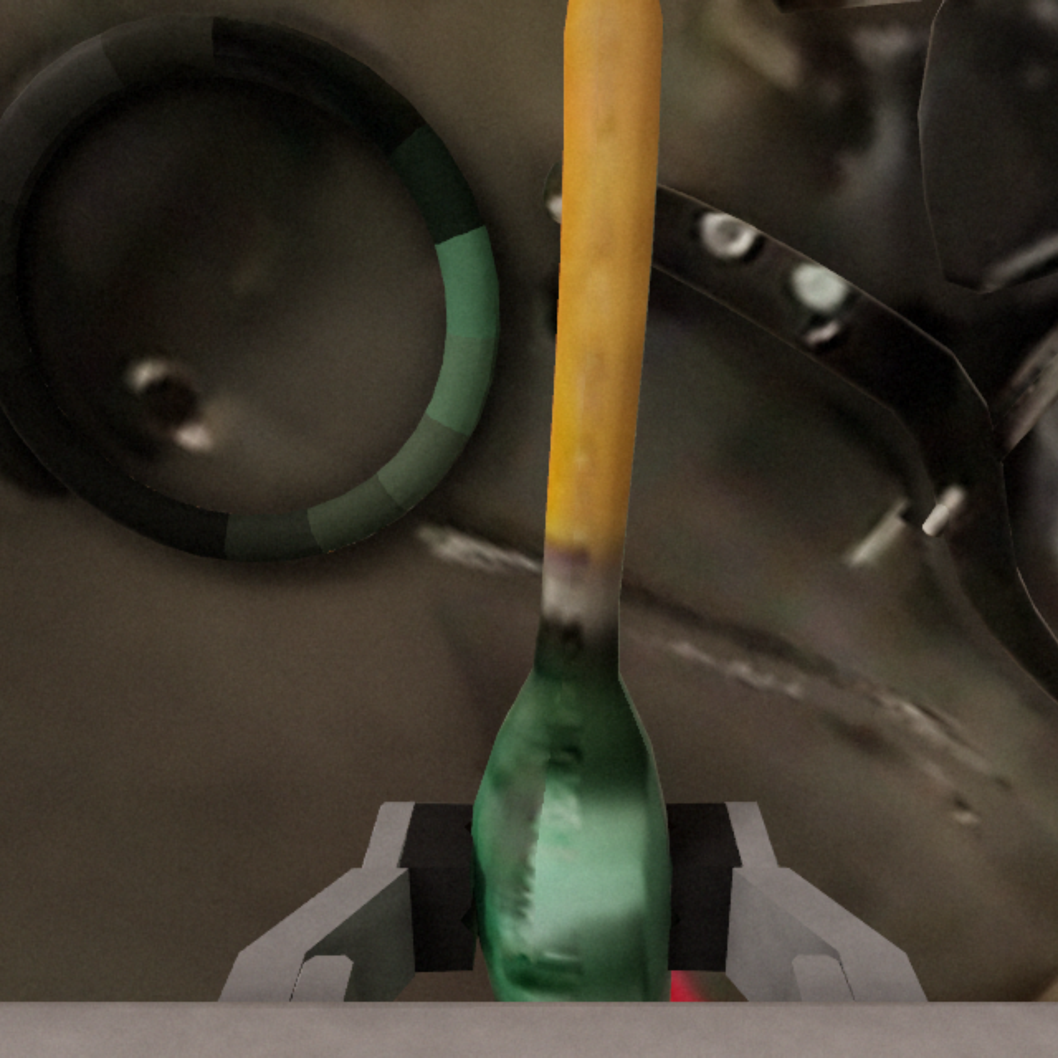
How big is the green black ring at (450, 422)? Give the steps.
Physical span ~ 9.8 cm
Opposite edges: (8, 419), (450, 154)
Span in pixels = sqrt((450 - 8)**2 + (419 - 154)**2) = 515 px
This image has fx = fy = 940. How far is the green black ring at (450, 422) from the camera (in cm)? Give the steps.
Distance = focal length * physical span / span in pixels = 940 * 9.8 / 515 = 17.9 cm
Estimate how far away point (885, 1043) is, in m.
0.088
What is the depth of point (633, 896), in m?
0.123
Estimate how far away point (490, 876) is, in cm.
12.8
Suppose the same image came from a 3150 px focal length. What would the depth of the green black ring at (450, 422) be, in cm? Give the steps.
Distance = focal length * physical span / span in pixels = 3150 * 9.8 / 515 = 59.9 cm
